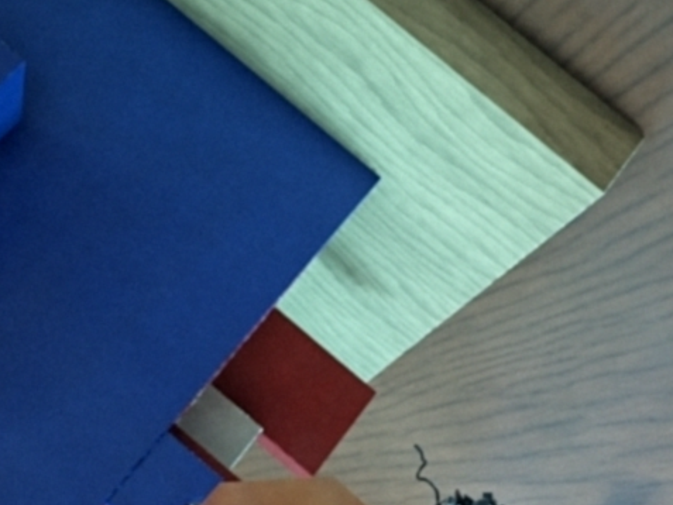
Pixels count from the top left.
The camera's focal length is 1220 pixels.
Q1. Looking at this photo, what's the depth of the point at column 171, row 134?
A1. 25.4 cm

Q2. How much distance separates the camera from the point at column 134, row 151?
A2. 25.0 cm

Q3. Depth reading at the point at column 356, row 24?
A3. 22.9 cm

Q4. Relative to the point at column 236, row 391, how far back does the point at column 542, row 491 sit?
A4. 9.0 cm

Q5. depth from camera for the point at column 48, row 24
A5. 25.4 cm

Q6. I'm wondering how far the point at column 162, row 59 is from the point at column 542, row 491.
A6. 19.2 cm

